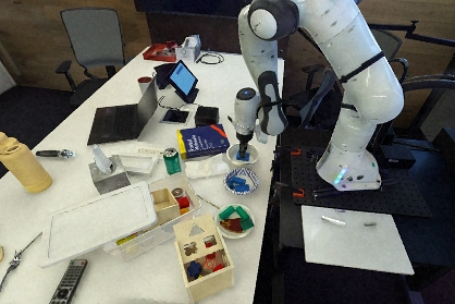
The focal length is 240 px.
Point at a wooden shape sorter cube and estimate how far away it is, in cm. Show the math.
Position in the image: (226, 272)
Edge pixels: (190, 219), (215, 294)
Apparent size = sqrt((215 - 190)^2 + (294 - 219)^2) = 79 px
Real size ≈ 23.7 cm
Distance from the camera = focal length * real size / apparent size = 240 * 23.7 / 79 = 72.0 cm
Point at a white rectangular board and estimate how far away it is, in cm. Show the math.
Position in the image: (377, 238)
Edge pixels: (303, 234), (402, 244)
Apparent size = sqrt((402 - 303)^2 + (244 - 234)^2) = 100 px
Real size ≈ 29.6 cm
Distance from the camera = focal length * real size / apparent size = 240 * 29.6 / 100 = 71.0 cm
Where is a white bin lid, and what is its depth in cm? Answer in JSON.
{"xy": [63, 225], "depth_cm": 77.9}
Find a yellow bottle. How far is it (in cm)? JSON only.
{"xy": [27, 172], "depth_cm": 92.8}
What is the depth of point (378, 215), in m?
0.806
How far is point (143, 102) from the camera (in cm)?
138.5
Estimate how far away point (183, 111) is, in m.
1.462
